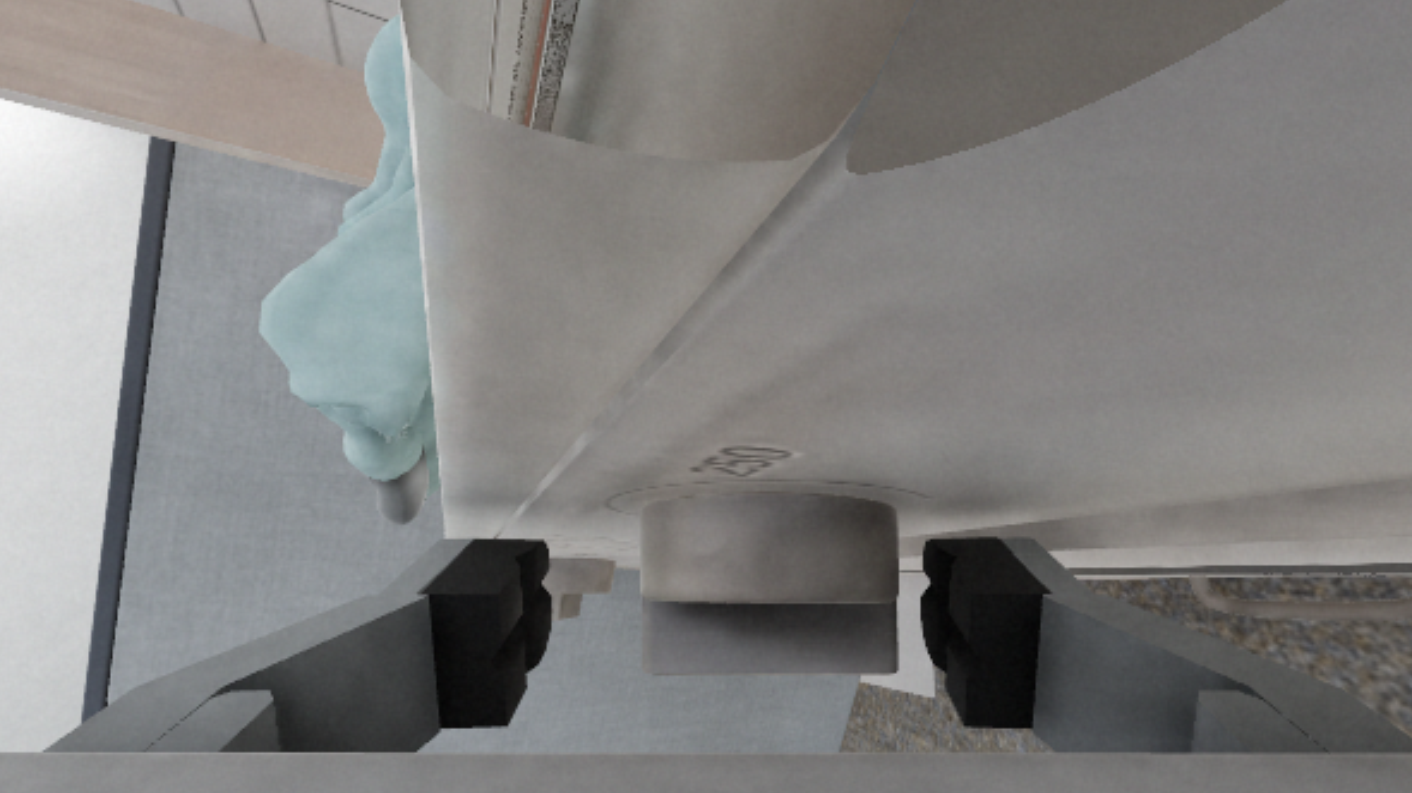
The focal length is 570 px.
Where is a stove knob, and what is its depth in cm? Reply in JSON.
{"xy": [720, 568], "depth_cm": 6.6}
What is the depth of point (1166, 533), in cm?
8.0
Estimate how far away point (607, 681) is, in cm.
60.4
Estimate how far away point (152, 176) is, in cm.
40.0
